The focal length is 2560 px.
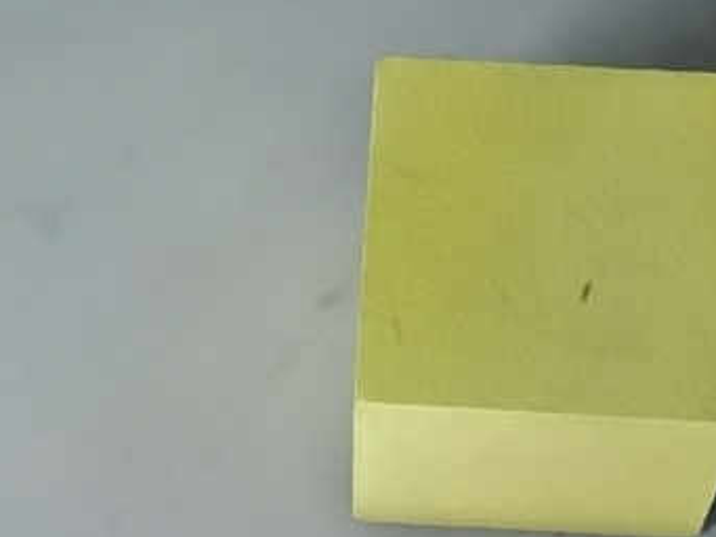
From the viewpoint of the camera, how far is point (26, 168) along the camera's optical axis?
1.549 feet

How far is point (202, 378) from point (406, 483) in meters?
0.050

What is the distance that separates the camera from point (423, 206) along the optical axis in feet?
1.321

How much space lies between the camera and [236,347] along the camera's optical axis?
0.458 meters

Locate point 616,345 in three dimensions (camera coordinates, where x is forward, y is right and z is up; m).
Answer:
(0.394, 0.040, -0.012)

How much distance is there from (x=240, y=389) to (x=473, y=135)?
0.075m

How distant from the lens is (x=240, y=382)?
0.455 m

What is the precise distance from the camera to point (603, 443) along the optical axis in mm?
400

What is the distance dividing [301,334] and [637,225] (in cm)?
8.1

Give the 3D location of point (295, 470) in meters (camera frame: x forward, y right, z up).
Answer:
(0.449, -0.011, -0.036)

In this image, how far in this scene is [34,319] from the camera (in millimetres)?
460

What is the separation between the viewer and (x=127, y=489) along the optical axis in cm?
44.7

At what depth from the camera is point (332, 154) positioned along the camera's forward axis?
1.552ft
